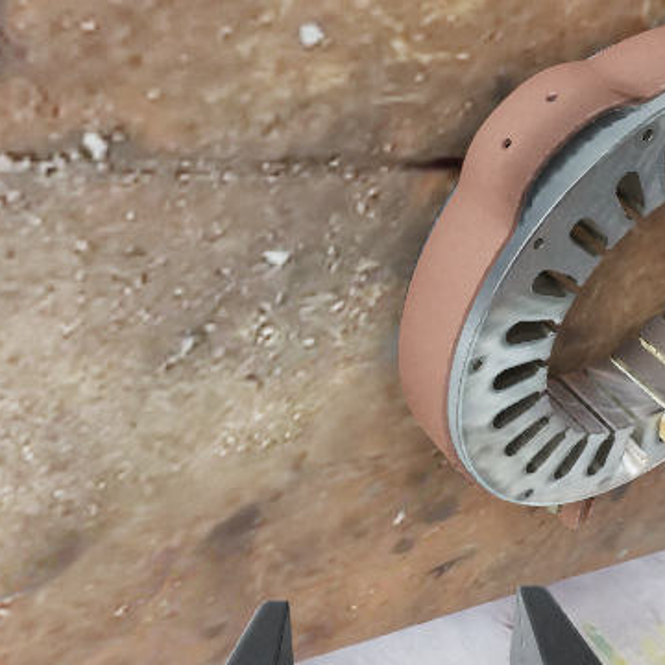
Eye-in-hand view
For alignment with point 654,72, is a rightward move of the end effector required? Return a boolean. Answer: True
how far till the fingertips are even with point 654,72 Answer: 5.5 in
